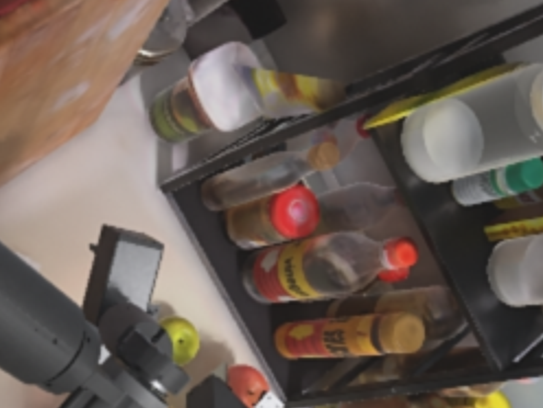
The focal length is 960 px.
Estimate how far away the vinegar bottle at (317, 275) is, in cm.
115.9
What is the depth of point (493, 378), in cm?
106.2
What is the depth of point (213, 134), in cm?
132.2
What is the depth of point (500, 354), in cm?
104.8
